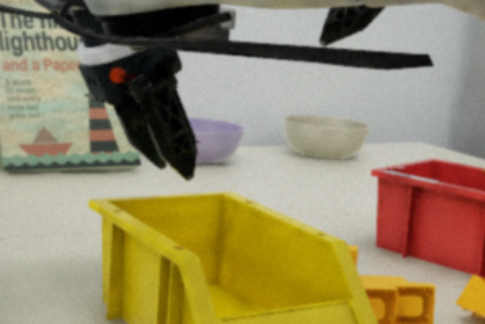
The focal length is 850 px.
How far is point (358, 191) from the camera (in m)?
1.059
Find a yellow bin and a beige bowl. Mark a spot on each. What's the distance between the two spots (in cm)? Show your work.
Yellow bin: pixel (175, 262), depth ≈ 49.7 cm
Beige bowl: pixel (344, 141), depth ≈ 123.6 cm
Gap in the image plane ≈ 24.5 cm
Depth gap = 123.6 - 49.7 = 73.9 cm
Straight-line distance = √(gap in the image plane² + depth gap²) = √(24.5² + 73.9²) = 77.9 cm
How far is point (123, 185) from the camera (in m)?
1.008
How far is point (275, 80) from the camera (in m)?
1.365
